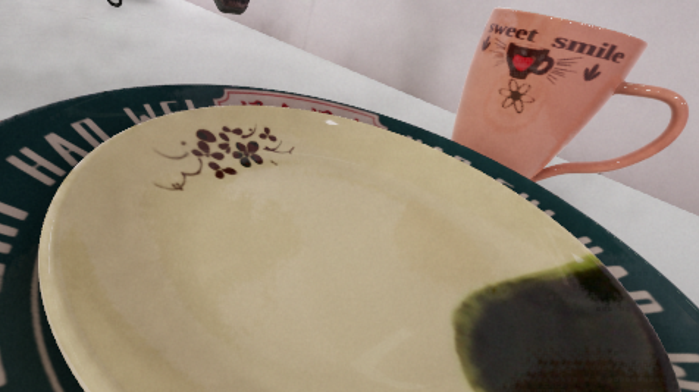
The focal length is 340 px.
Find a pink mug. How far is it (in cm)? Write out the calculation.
Location: (561, 93)
Opposite edges: (557, 175), (595, 25)
Size in the image = sqrt((595 - 557)**2 + (175 - 25)**2) = 155 px
Physical size ~ 7.5 cm
Distance from the camera = focal length * physical size / size in the image = 340 * 7.5 / 155 = 16.5 cm
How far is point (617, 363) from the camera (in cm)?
7.6
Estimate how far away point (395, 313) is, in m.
0.087
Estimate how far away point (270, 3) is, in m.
0.566
